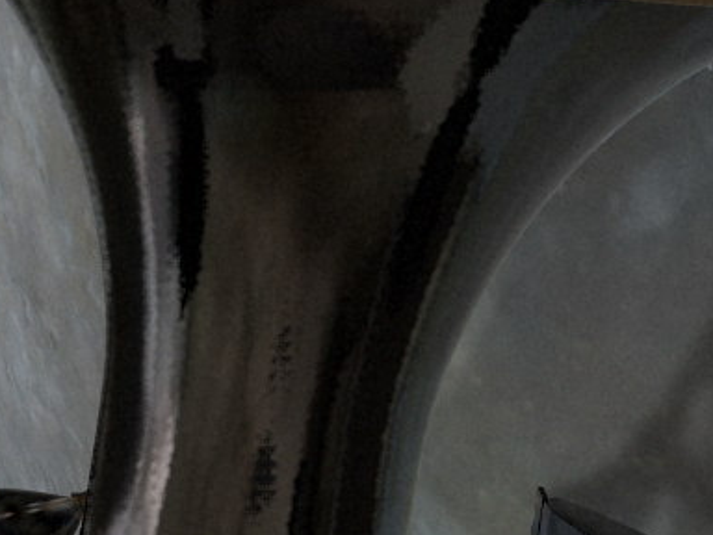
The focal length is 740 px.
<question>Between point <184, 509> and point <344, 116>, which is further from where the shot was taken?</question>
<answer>Point <184, 509></answer>
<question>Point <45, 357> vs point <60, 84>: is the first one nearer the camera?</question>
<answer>No</answer>
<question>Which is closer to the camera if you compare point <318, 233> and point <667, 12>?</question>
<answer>Point <667, 12></answer>
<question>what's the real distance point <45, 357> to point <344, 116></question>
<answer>About 75.1 cm</answer>
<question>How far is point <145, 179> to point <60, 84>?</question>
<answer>About 1.7 cm</answer>
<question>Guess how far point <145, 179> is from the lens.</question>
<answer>About 9.1 cm</answer>
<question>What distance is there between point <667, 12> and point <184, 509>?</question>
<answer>About 10.4 cm</answer>
